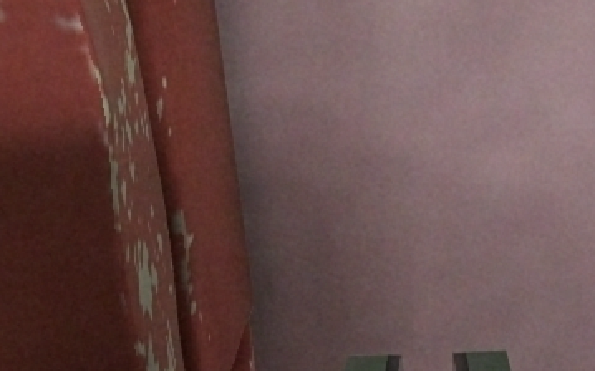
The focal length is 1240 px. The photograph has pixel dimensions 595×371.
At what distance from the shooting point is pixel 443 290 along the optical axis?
1.039 ft

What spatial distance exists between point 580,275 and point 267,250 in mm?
80

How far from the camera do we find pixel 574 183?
302 mm

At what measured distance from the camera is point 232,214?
0.300m

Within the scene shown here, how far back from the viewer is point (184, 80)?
260 mm

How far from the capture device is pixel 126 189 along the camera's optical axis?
0.684ft

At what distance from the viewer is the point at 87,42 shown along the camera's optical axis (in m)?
0.186

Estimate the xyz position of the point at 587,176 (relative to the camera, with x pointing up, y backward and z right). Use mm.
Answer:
(2, -301, 71)

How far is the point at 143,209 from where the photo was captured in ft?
0.733

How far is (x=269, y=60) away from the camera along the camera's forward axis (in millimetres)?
296

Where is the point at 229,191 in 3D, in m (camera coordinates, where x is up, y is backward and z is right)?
(-0.001, -0.297, -0.016)

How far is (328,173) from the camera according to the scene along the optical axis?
0.306 meters

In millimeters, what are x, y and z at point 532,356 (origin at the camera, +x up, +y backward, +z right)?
(-45, -322, 62)
